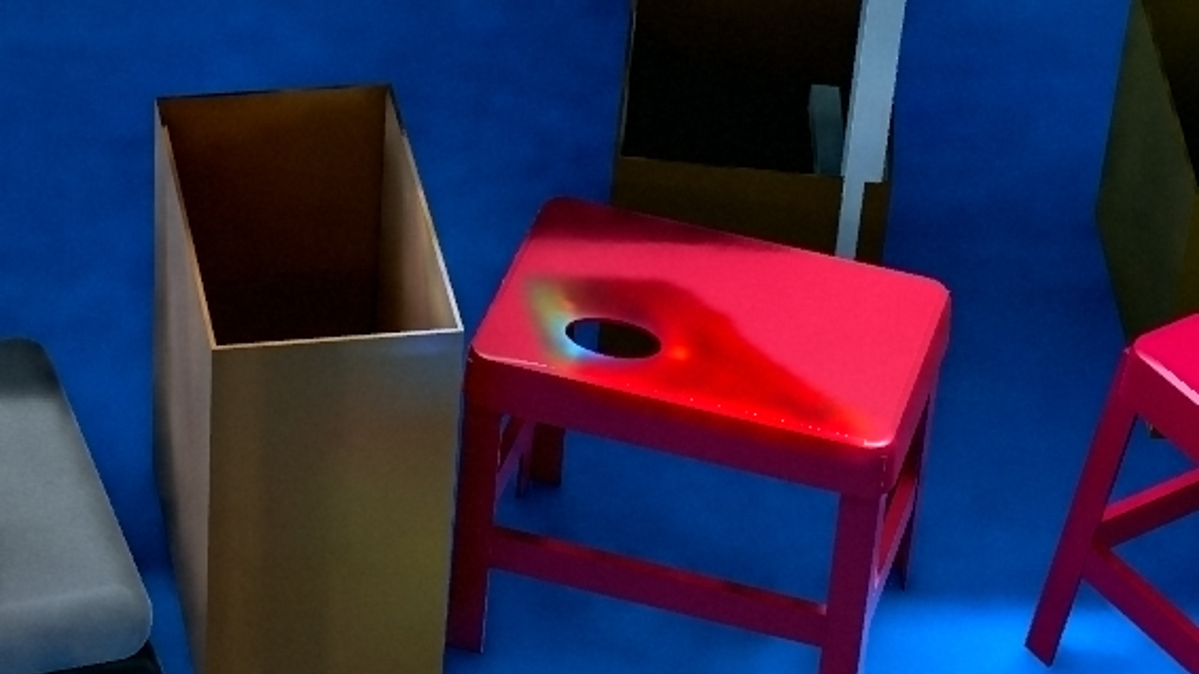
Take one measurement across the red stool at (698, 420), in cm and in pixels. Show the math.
True size ≈ 39.4 cm
Edge pixels: (656, 608), (740, 235)
Apparent size = sqrt((740 - 656)^2 + (608 - 235)^2) = 382 px
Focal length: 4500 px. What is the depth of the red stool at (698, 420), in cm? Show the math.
Depth = focal length * true size / apparent size = 4500 * 39.4 / 382 = 464.1 cm
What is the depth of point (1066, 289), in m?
5.265
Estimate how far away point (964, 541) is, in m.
4.897
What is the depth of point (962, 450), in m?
5.020
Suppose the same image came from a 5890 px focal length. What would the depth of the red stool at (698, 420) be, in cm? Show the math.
Depth = focal length * true size / apparent size = 5890 * 39.4 / 382 = 607.5 cm
